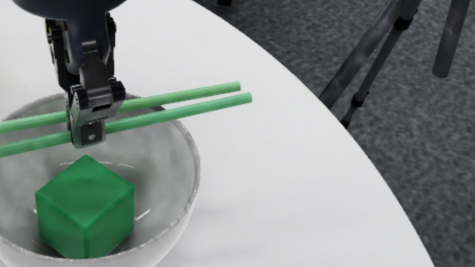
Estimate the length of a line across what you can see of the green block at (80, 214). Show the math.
Actual span ≈ 7.0 cm
Opposite edges: (50, 245), (119, 176)
Span in pixels = √((119 - 50)² + (245 - 176)²) = 98 px
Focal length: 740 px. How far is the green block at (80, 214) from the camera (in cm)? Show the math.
Distance from the camera = focal length · actual span / span in pixels = 740 · 7.0 / 98 = 52.9 cm
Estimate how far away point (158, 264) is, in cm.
54.0
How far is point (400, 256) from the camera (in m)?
0.573
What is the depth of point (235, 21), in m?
2.027
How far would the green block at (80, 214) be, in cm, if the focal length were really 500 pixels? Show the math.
Distance from the camera = focal length · actual span / span in pixels = 500 · 7.0 / 98 = 35.7 cm
